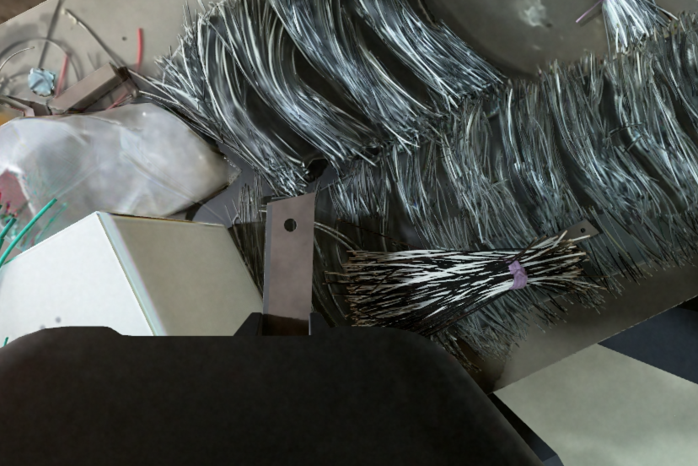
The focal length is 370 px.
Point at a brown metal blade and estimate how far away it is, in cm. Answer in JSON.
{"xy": [281, 263], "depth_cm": 13.9}
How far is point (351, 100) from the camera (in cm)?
40.7
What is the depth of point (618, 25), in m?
0.41
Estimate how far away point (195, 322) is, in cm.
23.3
